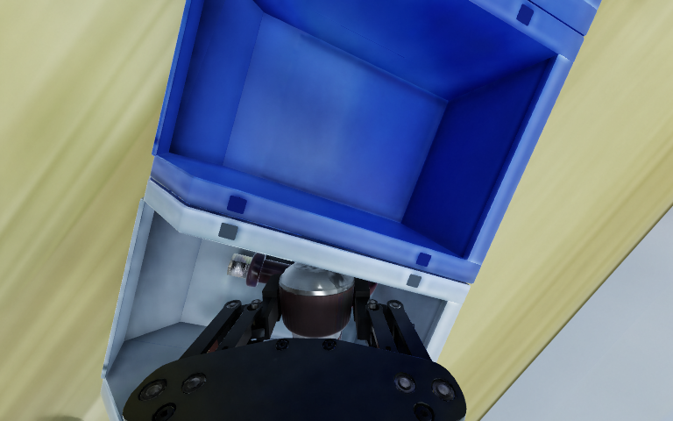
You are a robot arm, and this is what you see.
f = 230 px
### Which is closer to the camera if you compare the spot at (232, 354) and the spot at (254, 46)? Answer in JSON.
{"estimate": "spot at (232, 354)"}

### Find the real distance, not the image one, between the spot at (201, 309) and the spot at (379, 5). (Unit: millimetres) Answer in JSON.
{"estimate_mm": 223}

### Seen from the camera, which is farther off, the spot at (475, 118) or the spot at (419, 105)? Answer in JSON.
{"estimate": "spot at (419, 105)"}

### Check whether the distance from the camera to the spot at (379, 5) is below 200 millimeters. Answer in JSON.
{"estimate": true}

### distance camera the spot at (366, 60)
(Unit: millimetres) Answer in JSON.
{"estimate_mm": 157}

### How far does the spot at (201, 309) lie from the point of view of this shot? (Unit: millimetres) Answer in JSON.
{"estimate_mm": 173}

